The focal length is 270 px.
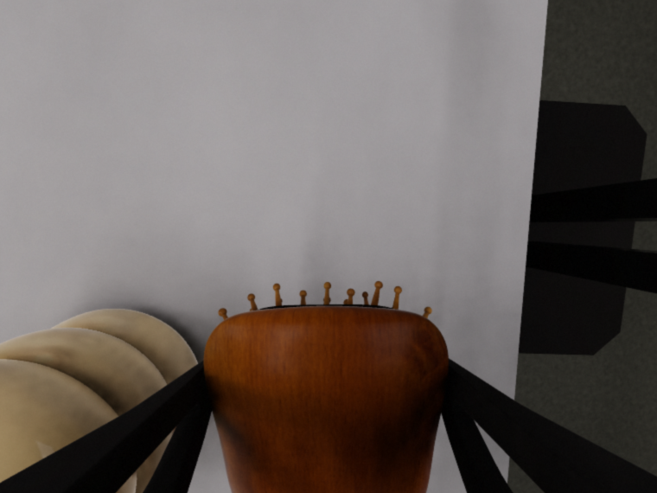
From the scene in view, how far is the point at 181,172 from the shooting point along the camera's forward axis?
171mm

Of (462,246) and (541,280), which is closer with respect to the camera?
(462,246)

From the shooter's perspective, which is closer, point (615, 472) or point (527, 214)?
point (615, 472)

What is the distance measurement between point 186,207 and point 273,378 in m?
0.13

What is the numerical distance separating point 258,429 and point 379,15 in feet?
0.73

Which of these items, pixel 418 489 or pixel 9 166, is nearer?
pixel 418 489

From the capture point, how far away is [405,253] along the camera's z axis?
7.10 inches

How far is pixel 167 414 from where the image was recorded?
0.237 ft

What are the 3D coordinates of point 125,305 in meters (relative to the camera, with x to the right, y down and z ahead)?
(-0.131, 0.038, 0.177)

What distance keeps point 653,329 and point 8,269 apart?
157.7 cm

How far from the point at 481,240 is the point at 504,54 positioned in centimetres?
11.7

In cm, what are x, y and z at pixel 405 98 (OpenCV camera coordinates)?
(4.9, -9.3, 17.2)

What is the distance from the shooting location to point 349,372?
80mm

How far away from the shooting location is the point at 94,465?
0.05m

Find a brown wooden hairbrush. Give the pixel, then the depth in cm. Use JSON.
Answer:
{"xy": [328, 401], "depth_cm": 8.3}

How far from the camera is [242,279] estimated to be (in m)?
0.18

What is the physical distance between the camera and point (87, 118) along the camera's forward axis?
0.546 ft

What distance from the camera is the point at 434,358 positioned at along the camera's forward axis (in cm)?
8.5
